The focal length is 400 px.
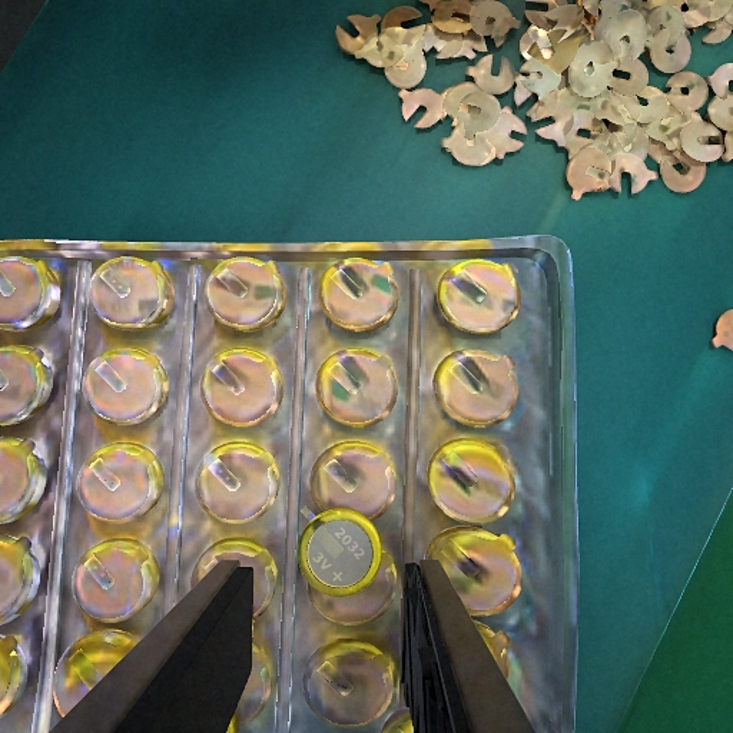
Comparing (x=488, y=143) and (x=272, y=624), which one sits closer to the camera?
(x=272, y=624)

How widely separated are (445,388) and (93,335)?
0.099 m

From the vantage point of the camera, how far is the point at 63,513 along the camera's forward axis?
107 mm

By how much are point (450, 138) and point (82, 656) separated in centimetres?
21.3

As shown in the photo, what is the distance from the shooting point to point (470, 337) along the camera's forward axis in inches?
4.35

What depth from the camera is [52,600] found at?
0.105 metres

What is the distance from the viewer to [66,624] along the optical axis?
0.349 feet

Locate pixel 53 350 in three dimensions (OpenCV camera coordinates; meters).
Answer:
(-0.087, -0.005, 0.112)

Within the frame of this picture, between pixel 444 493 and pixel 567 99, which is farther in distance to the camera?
pixel 567 99

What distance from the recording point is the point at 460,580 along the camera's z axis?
0.101 metres

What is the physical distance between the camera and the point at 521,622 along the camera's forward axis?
0.342 ft

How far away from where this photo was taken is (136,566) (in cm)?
10.3

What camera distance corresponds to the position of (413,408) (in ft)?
0.354

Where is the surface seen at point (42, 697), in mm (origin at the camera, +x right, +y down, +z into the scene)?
(-83, 85, 103)

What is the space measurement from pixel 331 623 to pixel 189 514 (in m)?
0.047

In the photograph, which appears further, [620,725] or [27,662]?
[620,725]
